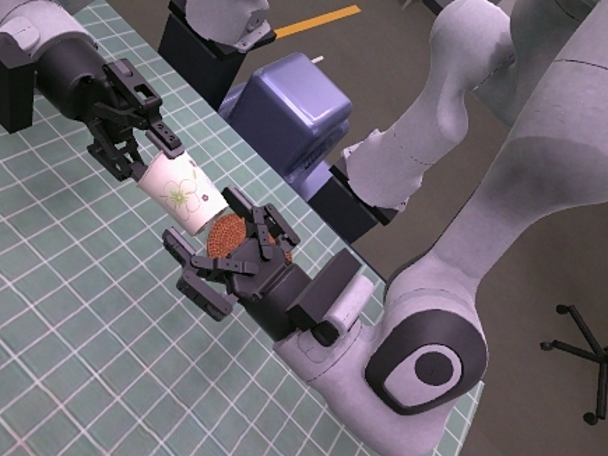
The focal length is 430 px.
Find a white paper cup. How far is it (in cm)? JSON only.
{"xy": [186, 202], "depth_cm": 43.0}
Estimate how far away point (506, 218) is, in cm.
43.2
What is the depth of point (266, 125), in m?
0.97
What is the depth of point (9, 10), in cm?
42.2
